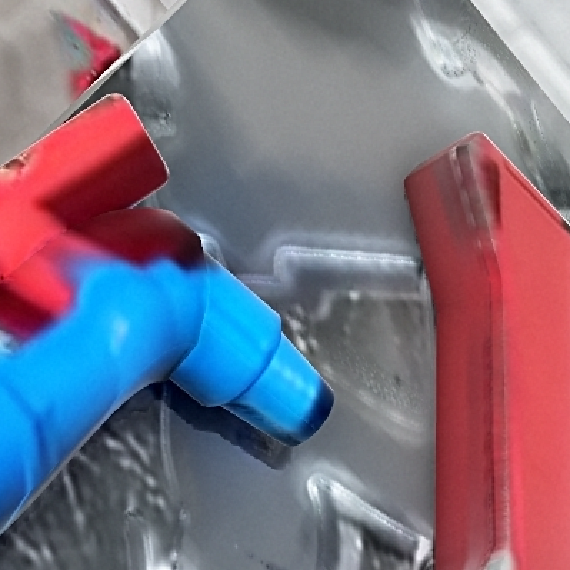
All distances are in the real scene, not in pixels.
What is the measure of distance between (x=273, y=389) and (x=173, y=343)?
26 mm

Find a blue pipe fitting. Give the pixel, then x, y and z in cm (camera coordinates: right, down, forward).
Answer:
(2, 305), at (-4.3, 0.3, 26.1)

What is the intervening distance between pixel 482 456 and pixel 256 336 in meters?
0.070

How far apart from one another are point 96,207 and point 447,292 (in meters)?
0.111

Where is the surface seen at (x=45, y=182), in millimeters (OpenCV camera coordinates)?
(-39, -17, 282)

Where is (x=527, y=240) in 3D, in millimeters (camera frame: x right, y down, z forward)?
(53, -10, 377)

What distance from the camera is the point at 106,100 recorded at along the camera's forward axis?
11.84 inches

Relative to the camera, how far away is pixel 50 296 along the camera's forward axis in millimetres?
265

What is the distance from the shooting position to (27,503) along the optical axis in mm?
257

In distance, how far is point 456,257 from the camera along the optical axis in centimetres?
37.5

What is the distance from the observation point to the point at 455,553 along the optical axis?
1.112ft

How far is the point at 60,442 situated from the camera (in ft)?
0.842

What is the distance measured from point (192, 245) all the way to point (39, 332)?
0.041 metres

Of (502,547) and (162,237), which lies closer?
(162,237)

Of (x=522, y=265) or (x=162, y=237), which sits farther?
(x=522, y=265)

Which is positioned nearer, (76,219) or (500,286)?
(76,219)

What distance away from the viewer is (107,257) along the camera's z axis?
275 millimetres

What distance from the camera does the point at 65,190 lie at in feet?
0.932
